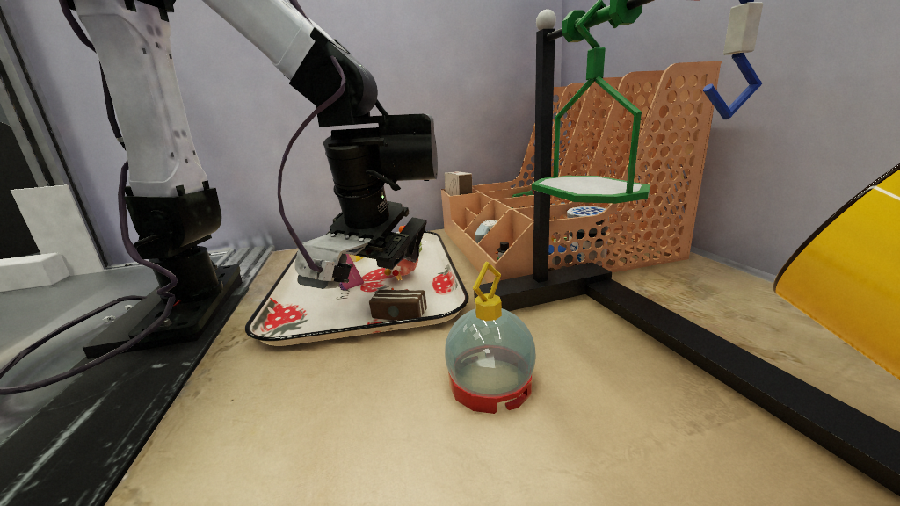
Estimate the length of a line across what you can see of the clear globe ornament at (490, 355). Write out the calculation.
Real size ≈ 10.2 cm
Edges: (477, 277), (498, 402)
Size in pixels = √((498 − 477)² + (402 − 277)²) = 127 px
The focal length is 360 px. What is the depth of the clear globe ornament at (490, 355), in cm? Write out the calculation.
Depth = focal length × real size / size in pixels = 360 × 10.2 / 127 = 28.9 cm
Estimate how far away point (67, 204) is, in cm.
63.9
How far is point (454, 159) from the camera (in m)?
0.803
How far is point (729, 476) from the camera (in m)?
0.236
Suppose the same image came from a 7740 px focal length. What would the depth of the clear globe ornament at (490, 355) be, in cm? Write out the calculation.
Depth = focal length × real size / size in pixels = 7740 × 10.2 / 127 = 621.6 cm
